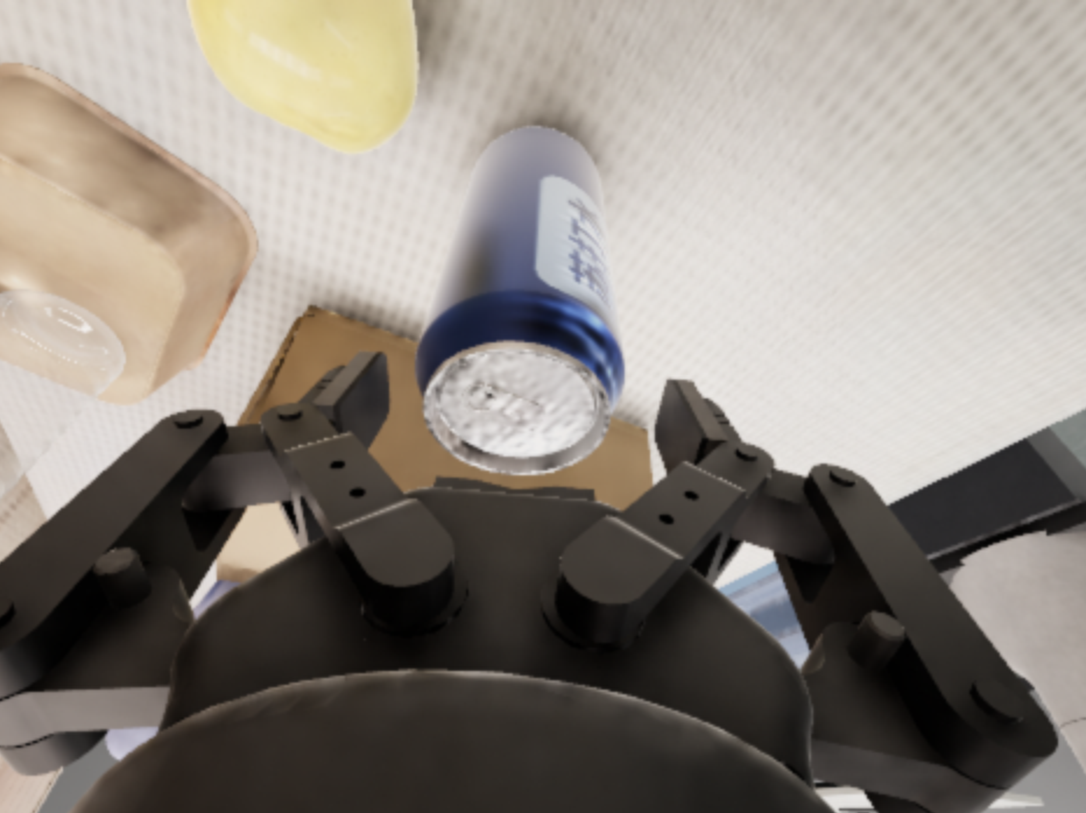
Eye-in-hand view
Prompt: Compare the depth of the light brown container located at (64, 222) and the blue drink can located at (546, 294). Which is farther?
Response: the light brown container

Prompt: Is the blue drink can located at (546, 294)'s width under 4.4 cm? True or false?
Response: false

Prompt: Give the 3D distance separating the blue drink can located at (546, 294) and the light brown container located at (64, 222). Measure in centimetres.
Response: roughly 23.7 cm

